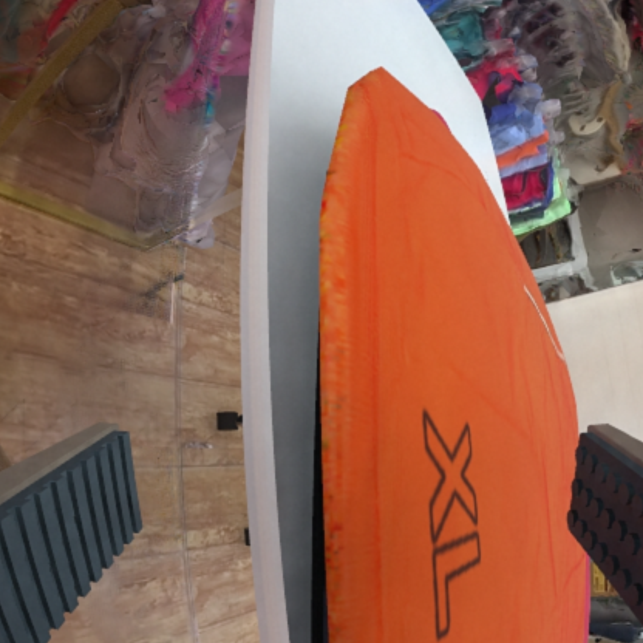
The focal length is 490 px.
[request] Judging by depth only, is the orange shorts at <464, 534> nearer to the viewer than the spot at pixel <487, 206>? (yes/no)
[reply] Yes.
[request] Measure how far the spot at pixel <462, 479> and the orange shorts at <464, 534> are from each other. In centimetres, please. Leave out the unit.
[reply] 1.7
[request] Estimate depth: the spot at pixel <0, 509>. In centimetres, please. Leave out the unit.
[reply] 4.7
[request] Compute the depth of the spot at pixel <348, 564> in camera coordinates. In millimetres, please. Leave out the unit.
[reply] 88
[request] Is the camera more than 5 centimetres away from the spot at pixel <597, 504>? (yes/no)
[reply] Yes.
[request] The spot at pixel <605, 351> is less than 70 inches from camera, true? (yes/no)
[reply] Yes.
